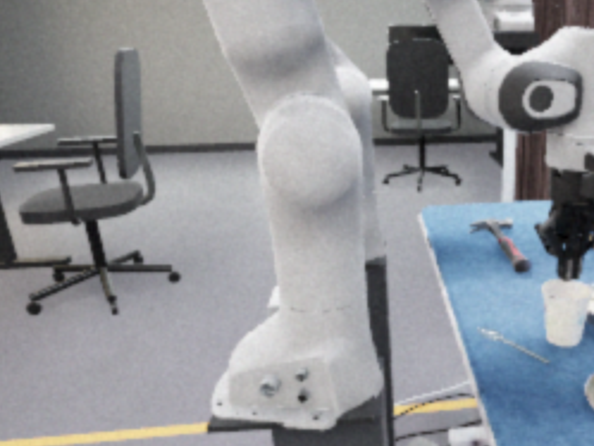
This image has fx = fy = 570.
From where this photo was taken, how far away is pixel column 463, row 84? Its depth is about 77.9cm.
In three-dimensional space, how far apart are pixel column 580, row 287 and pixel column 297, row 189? Looks like 50.4cm.
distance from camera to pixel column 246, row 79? Somewhere near 67.4cm.
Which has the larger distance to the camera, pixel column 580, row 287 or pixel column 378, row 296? It's pixel column 378, row 296.
